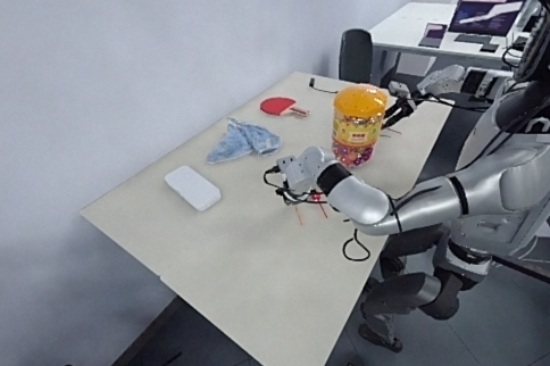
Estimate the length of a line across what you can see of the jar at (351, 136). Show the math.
Actual span ~ 13.8 cm
Edges: (330, 135), (377, 138)
Apparent span = sqrt((377 - 330)**2 + (138 - 135)**2) = 47 px
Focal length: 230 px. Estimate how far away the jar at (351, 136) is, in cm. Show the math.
Distance = focal length * actual span / apparent span = 230 * 13.8 / 47 = 67.5 cm
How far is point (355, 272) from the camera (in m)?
0.525
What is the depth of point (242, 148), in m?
0.834
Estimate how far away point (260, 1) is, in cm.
95.6
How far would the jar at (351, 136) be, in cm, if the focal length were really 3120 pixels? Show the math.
Distance = focal length * actual span / apparent span = 3120 * 13.8 / 47 = 916.1 cm
